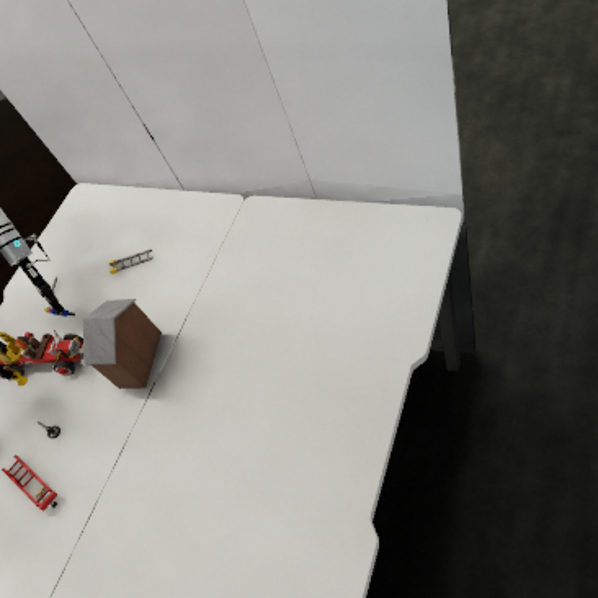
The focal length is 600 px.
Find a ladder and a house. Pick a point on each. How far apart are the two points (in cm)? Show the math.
Ladder: at (33, 499), depth ≈ 125.3 cm
House: at (129, 329), depth ≈ 132.2 cm
Difference in the image plane ≈ 39.7 cm
Depth difference = 132.2 − 125.3 = 6.9 cm
Distance = √(difference in the image plane² + depth difference²) = √(39.7² + 6.9²) = 40.3 cm
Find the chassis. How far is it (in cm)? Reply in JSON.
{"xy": [69, 350], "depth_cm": 139.9}
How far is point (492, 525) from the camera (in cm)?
176.0
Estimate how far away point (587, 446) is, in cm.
181.9
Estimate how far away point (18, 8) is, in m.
1.32
